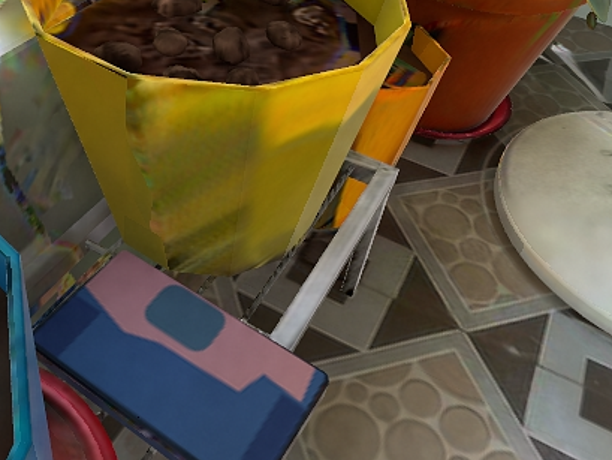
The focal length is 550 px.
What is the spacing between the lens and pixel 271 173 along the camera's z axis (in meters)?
0.284

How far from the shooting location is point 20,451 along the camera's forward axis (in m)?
0.110

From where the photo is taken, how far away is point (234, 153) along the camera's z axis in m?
0.260

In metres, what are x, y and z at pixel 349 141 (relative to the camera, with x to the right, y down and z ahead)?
(0.025, -0.052, 0.332)

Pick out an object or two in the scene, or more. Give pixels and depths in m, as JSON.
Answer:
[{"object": "blue rectangular slab", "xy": [181, 372], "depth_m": 0.290}]

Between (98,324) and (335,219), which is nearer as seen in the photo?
(98,324)

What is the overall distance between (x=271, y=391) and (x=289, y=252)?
11.9 centimetres

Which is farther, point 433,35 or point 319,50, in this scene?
point 433,35

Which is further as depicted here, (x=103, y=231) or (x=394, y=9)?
(x=103, y=231)

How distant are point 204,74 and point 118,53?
4.4 cm

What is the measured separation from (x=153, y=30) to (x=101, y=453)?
0.226 meters

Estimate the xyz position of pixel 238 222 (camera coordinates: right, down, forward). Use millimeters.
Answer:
(-39, -4, 309)

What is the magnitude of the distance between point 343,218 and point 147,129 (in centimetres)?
39.0

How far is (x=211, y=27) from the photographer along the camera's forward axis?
315 millimetres

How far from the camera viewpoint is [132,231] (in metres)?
0.344

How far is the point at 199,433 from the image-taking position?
0.885ft

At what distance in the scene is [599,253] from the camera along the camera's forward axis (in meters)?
0.609

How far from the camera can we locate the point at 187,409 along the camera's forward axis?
0.277 m
